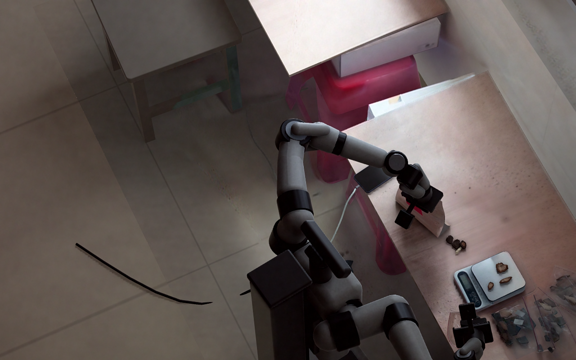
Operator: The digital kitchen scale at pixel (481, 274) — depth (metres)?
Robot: 4.61 m
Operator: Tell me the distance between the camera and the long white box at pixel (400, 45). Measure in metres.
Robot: 5.11 m
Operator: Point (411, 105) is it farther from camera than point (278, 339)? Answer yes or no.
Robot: yes
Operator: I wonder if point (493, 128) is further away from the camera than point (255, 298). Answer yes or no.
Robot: yes
